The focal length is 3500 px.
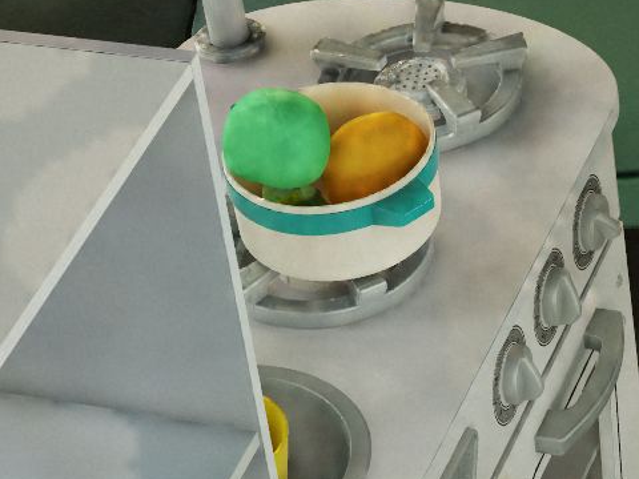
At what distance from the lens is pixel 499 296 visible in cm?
202.2

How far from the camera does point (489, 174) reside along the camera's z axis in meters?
2.12

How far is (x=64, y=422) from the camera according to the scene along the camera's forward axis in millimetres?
1737

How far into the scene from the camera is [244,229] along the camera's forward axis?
6.629 ft

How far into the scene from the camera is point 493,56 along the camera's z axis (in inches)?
85.63

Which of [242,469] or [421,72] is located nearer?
[242,469]

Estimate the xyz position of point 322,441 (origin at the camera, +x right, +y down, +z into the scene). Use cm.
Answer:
(0.2, 11.4, 198.1)

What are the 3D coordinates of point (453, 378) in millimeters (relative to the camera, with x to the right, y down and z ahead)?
(75, 78, 1969)

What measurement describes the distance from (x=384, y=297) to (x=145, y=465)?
0.35 m

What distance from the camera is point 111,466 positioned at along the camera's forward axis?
1.71 meters

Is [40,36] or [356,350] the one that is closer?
[40,36]

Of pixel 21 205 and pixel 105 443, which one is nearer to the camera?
pixel 21 205

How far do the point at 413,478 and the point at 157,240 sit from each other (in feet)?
1.02

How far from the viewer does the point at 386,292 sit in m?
2.02

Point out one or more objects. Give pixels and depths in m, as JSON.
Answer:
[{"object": "green rounded toy", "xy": [282, 123], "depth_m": 1.980}]

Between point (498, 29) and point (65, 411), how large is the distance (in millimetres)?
592

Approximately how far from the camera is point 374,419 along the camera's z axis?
1.95 metres

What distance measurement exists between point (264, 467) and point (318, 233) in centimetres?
27.9
